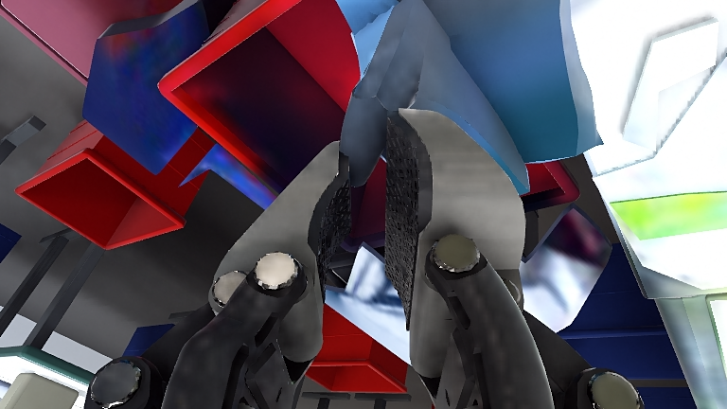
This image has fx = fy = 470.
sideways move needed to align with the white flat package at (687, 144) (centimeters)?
The lateral offset of the white flat package at (687, 144) from the gripper fingertips is 22.1 centimeters right.

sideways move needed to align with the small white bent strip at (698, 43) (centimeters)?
The lateral offset of the small white bent strip at (698, 43) from the gripper fingertips is 18.5 centimeters right.

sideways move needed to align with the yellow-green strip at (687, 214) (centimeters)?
The lateral offset of the yellow-green strip at (687, 214) from the gripper fingertips is 25.4 centimeters right.

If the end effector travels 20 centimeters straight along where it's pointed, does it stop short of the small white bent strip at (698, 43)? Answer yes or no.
No

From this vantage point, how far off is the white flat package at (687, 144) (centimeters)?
The distance from the camera to the white flat package at (687, 144) is 32.9 centimeters.

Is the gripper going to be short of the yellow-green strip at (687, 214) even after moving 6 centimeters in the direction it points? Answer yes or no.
Yes

